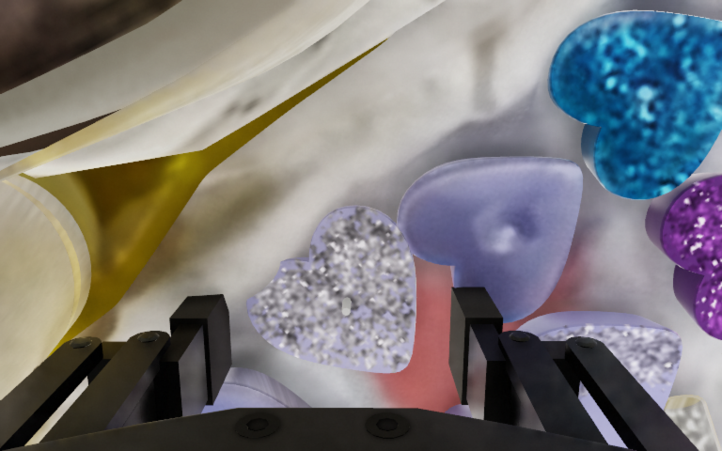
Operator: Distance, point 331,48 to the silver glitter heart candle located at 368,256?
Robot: 4.9 cm.
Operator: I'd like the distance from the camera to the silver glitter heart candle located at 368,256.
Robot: 12.3 cm.
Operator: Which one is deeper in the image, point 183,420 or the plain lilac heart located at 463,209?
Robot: The plain lilac heart located at 463,209.
